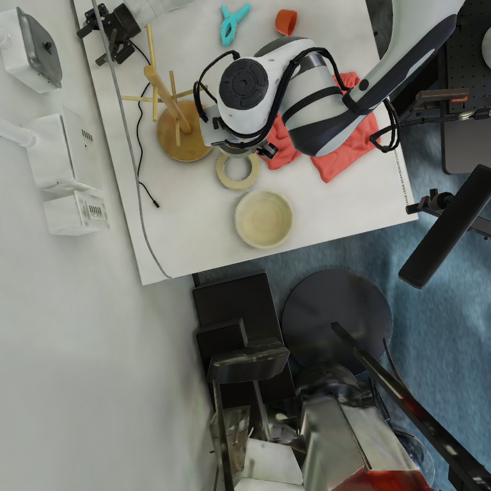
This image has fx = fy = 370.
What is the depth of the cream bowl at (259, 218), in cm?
93.4
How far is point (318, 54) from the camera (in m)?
0.546
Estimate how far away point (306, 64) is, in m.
0.532
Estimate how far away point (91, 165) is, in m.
0.698
